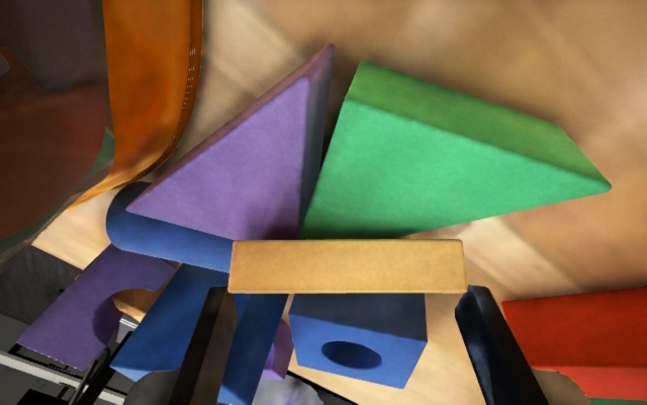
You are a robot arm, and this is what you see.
farther one between the purple triangle block at pixel (236, 184) and point (498, 159) ... the purple triangle block at pixel (236, 184)
lens-to-small green block at pixel (454, 144) distance ... 2.9 inches
excess range of point (298, 299) relative to the tan block at pixel (311, 262) ... 3.0 inches
point (437, 67) distance from viewpoint ... 3.8 inches
point (499, 41) camera distance ... 3.5 inches
camera-to-point (308, 34) distance ... 3.9 inches
camera range to point (585, 193) ... 3.0 inches
